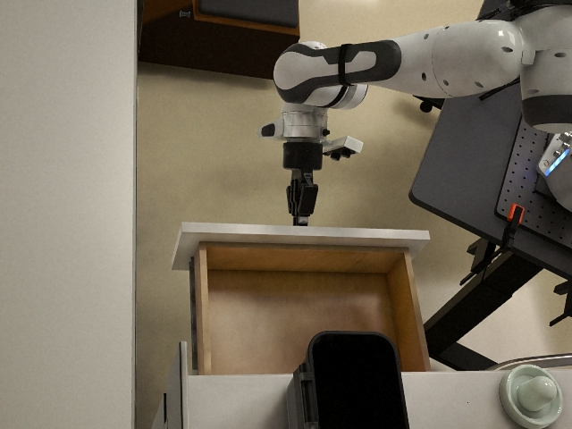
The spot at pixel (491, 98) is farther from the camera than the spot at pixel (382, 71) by 1.6 feet.
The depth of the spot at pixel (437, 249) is 7.8 feet.
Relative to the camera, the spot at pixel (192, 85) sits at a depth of 8.1 feet.
